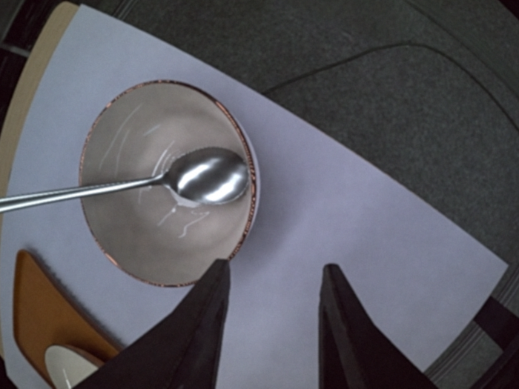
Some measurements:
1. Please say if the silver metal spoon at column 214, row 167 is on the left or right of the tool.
left
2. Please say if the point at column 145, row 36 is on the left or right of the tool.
left
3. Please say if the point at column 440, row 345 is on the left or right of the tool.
right
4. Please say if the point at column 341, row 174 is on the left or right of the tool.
right
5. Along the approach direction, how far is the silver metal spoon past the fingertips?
3.1 inches
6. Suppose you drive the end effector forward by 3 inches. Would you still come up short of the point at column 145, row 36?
yes
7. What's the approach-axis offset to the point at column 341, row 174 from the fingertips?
3.7 inches
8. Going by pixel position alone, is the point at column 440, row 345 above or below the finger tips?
below
